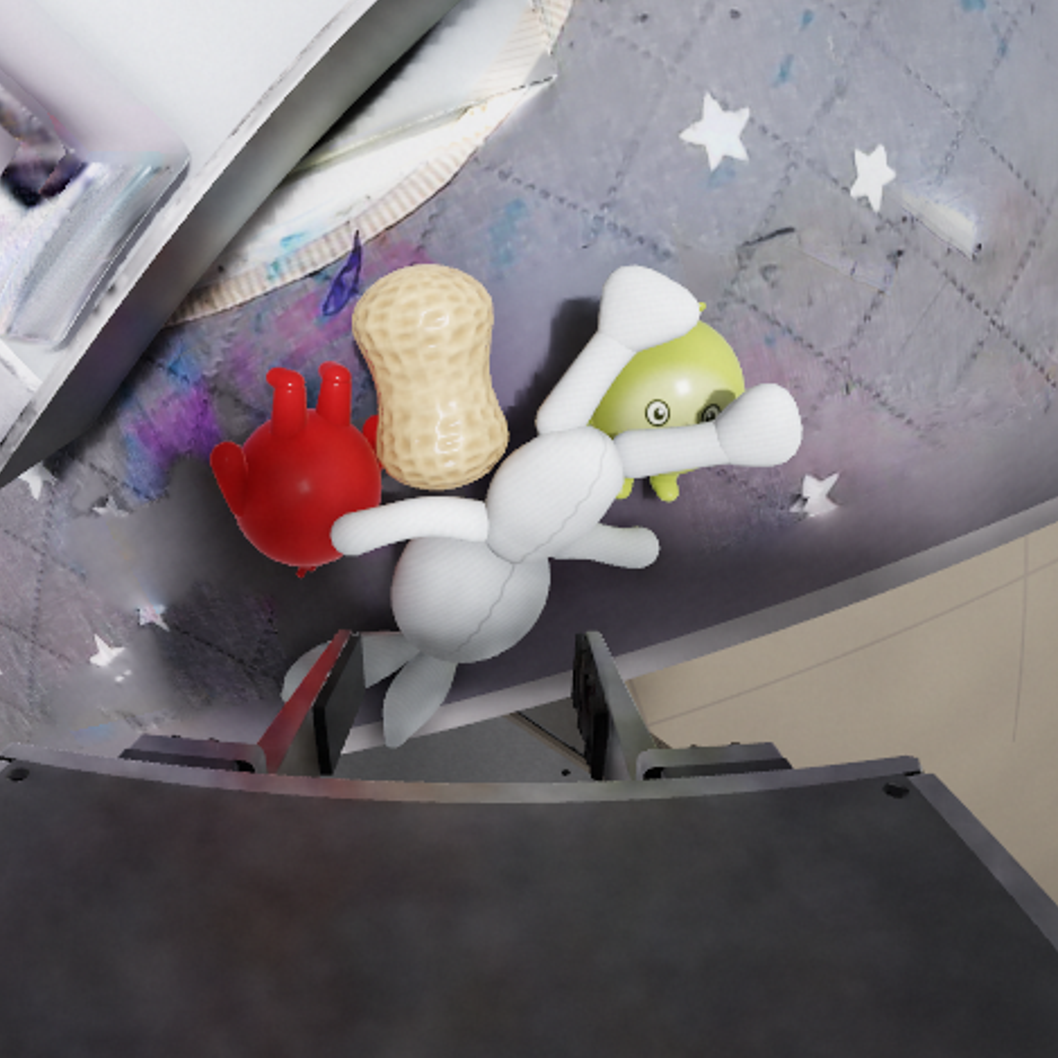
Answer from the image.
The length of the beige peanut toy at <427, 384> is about 2.6 inches.
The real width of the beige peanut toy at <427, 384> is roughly 1.4 inches.
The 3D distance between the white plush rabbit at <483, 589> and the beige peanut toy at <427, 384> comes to 2.5 inches.
